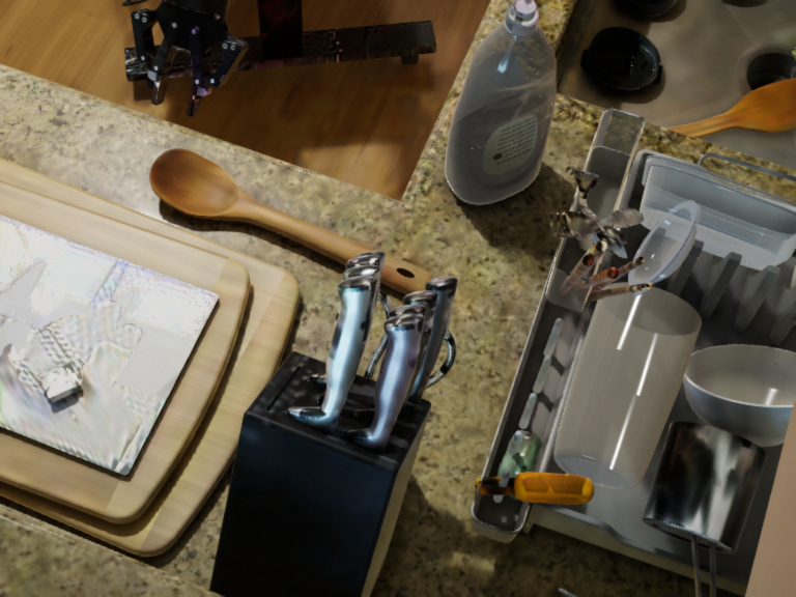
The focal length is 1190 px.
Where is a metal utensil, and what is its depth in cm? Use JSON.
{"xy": [581, 220], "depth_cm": 100.2}
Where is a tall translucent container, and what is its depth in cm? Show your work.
Pixel: (623, 410)
Edge pixels: (575, 369), (673, 403)
Apparent size = sqrt((673 - 575)**2 + (403 - 369)**2) = 104 px
Physical size ~ 9.1 cm
Distance from the camera = focal length * physical size / apparent size = 1190 * 9.1 / 104 = 104.1 cm
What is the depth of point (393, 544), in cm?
110.9
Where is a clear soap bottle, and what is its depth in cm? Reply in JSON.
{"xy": [509, 142], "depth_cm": 119.8}
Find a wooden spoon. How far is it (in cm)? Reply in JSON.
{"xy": [178, 172], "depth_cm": 126.0}
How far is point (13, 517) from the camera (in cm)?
99.4
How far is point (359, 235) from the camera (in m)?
1.256
